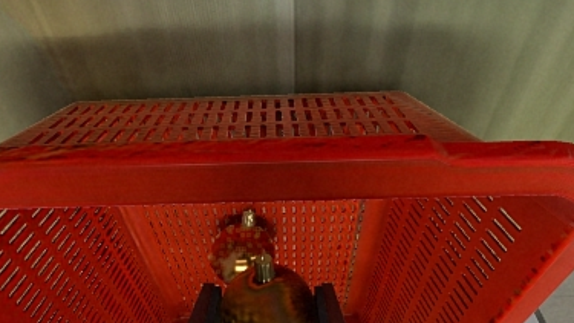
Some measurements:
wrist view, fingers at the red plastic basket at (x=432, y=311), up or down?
Down.
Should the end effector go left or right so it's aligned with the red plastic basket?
Right.
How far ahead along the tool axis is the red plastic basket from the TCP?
6.9 centimeters.
